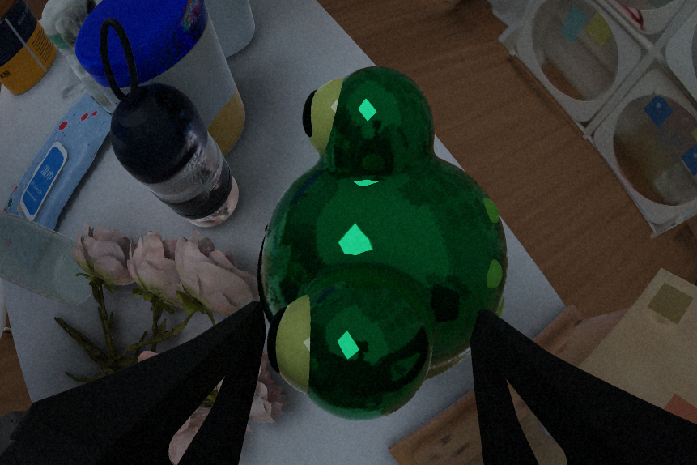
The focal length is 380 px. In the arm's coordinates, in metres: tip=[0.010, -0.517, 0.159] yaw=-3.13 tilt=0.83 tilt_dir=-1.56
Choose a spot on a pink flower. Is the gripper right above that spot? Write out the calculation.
Pink flower: at (215, 280)
Going straight down, the gripper lands at: (362, 339)
Offset right in the picture ≈ -0.119 m
Offset up in the picture ≈ 0.032 m
Picture right, in the arm's axes = (cos(yaw), sin(yaw)) = (cos(-3.13), sin(-3.13)) = (-1.000, -0.012)
Picture up, in the arm's axes = (-sin(yaw), cos(yaw)) = (0.012, -1.000)
Move = offset right · picture right + offset up · picture up = -0.119 · (-1.000, -0.012) + 0.032 · (0.012, -1.000) = (0.119, -0.031) m
New position = tip + move = (0.010, -0.517) + (0.119, -0.031) = (0.129, -0.548) m
Distance to move = √(0.119² + (-0.031)²) = 0.123 m
Lined up (within 0.02 m)? 0.123 ≥ 0.02, so no
